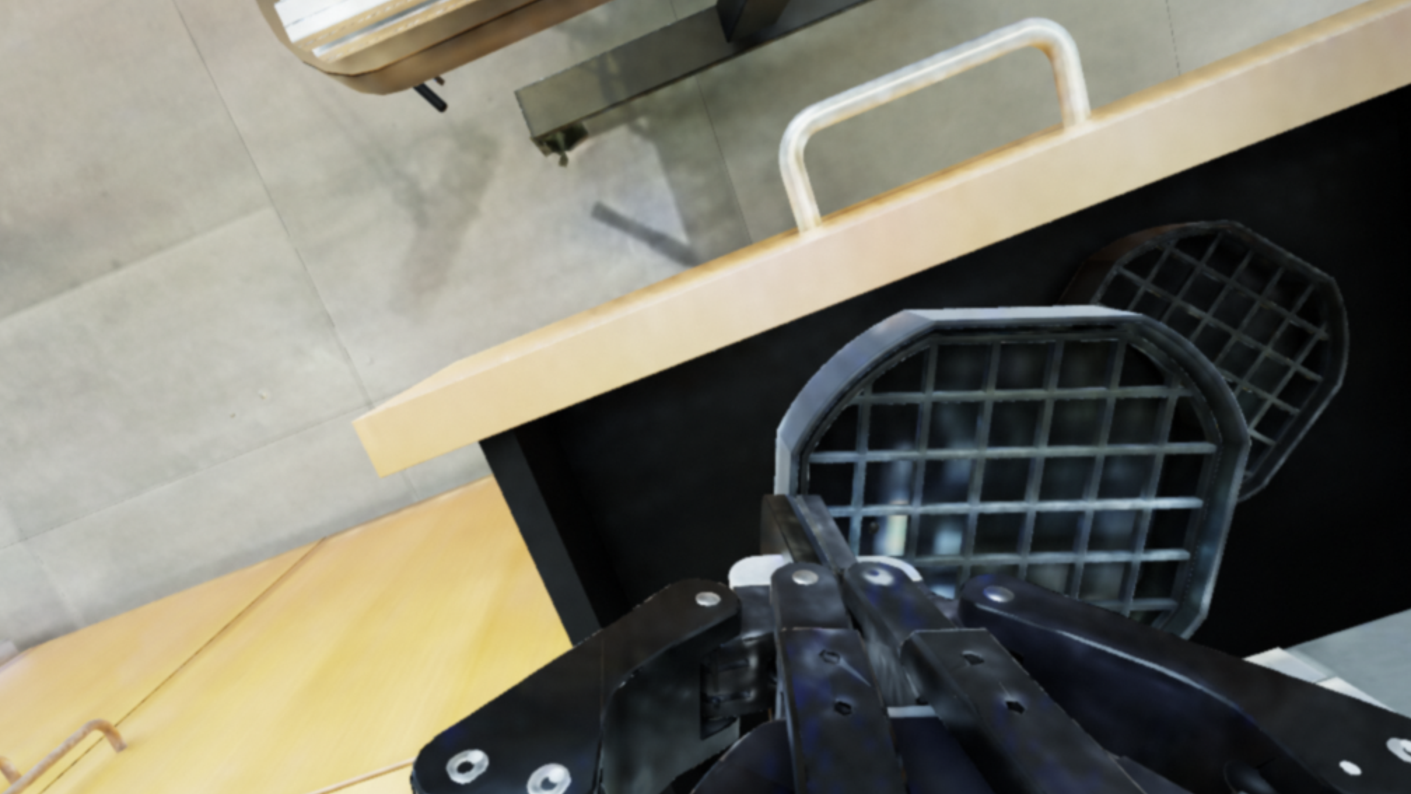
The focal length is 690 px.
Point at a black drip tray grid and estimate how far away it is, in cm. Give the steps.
Location: (861, 397)
Endpoints: (994, 564), (1028, 331)
Size in pixels = √((1028 − 994)² + (564 − 331)²) = 235 px
Physical size ≈ 5.8 cm
Distance = focal length × physical size / size in pixels = 690 × 5.8 / 235 = 17.0 cm
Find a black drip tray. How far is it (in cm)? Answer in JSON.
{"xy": [1225, 489], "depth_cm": 16.2}
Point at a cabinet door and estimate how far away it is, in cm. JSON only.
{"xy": [473, 609], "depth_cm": 51.5}
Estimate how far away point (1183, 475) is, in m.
0.174
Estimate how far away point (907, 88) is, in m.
0.228
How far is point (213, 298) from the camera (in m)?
0.989
